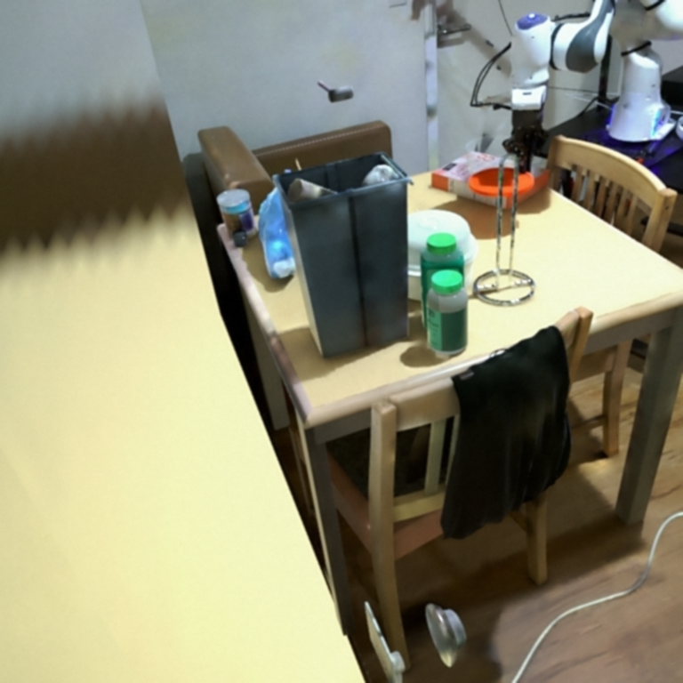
Is the separation between the grey bin located at (333,250) and the camera under 0.8 metres? (yes/no)
=> No
Could you estimate how far the black jacket located at (516,468) is from the camera? Reply in plain English.
=> The black jacket located at (516,468) appears at a camera distance of 1.23 metres.
Which one is less deep in the scene, the green lid container located at (443,291) or the wooden chair located at (623,180)? Reply in plain English.
=> Looking at the green lid container located at (443,291) and the wooden chair located at (623,180), what sits nearer the lens is the green lid container.
How far from the camera would you say pixel (665,94) is? Reply in plain English.
=> Along the camera's viewing axis, pixel (665,94) is 2.35 metres out.
